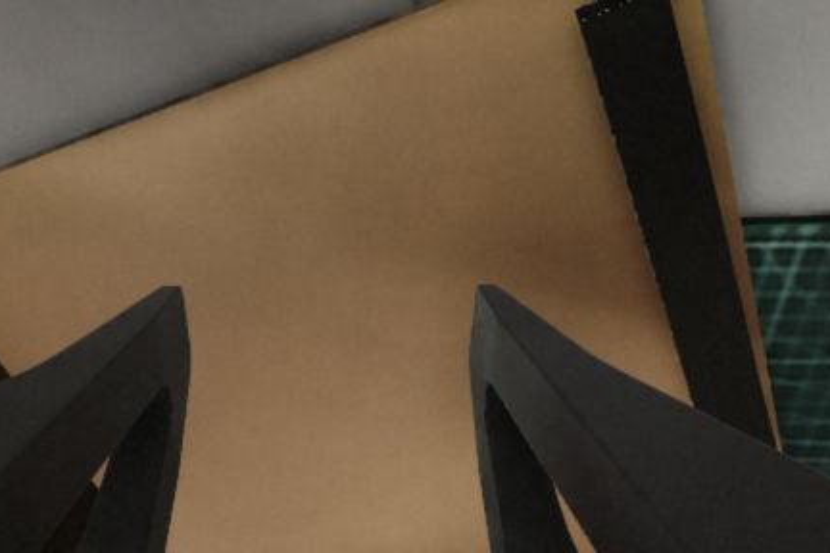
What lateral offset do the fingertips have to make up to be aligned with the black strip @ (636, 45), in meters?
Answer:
right 0.083
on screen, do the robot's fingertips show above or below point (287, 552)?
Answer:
above
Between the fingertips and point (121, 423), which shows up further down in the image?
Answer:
point (121, 423)
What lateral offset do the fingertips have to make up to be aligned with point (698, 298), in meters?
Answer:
right 0.119
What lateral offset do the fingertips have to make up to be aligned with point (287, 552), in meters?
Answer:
left 0.023
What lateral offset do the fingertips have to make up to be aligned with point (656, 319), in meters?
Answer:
right 0.109
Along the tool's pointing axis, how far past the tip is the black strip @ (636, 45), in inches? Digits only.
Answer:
5.3
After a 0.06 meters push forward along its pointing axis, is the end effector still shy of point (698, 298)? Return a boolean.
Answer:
true
